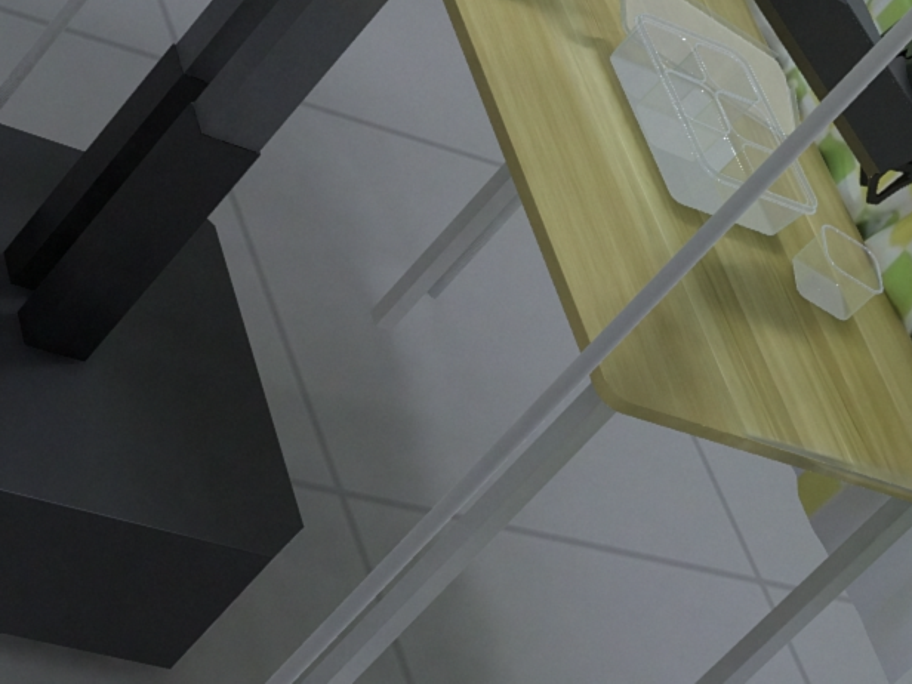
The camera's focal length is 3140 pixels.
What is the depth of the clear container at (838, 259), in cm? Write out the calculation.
Physical span ≈ 9.7 cm
Edge pixels: (806, 245), (866, 301)
Apparent span = √((866 − 806)² + (301 − 245)²) = 82 px
Depth = focal length × physical span ÷ apparent span = 3140 × 9.7 ÷ 82 = 371.4 cm
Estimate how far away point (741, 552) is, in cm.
465.1
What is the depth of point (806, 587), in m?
3.66
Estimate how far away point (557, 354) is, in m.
4.72
